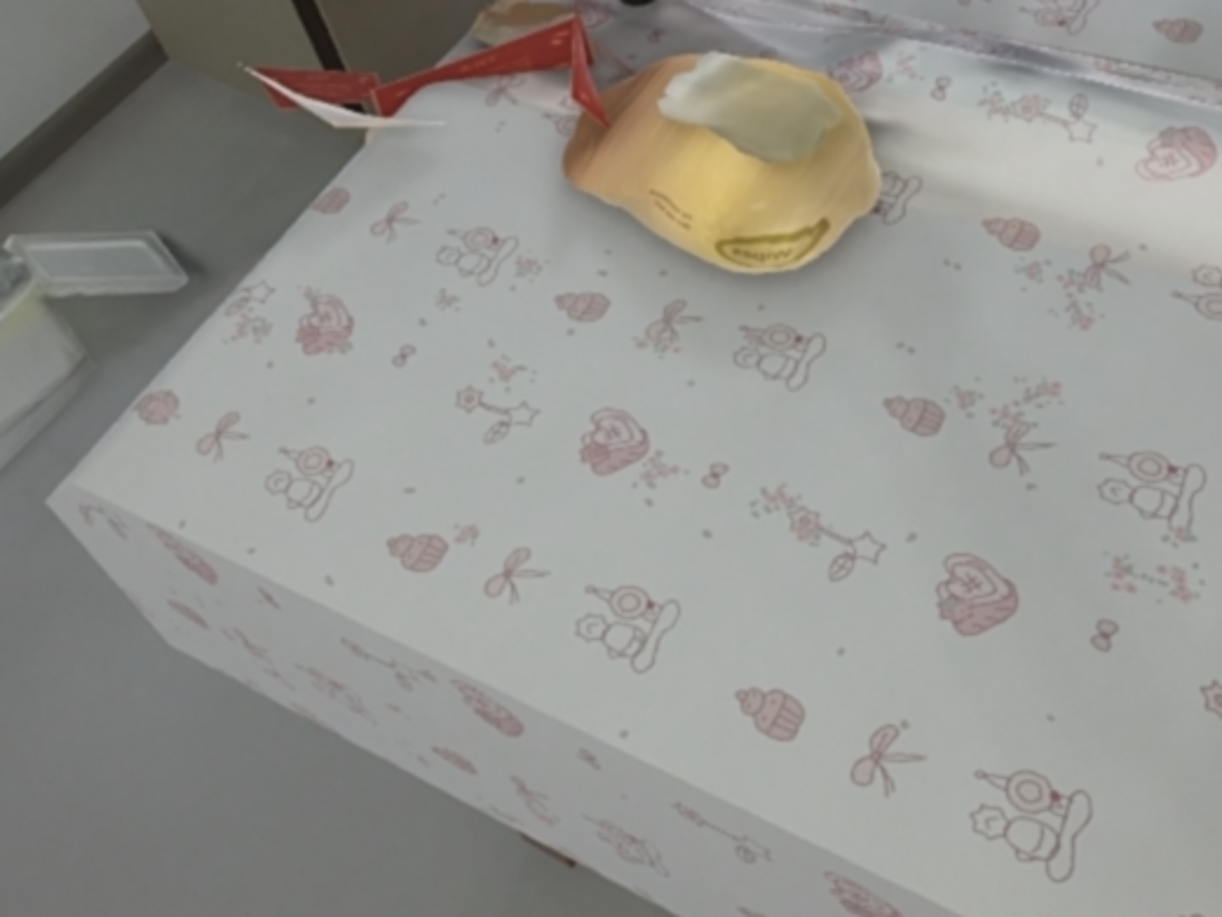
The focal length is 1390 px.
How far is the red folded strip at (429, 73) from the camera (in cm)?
90.0
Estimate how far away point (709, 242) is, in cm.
76.8
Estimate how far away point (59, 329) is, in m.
1.820
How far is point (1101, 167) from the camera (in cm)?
78.5
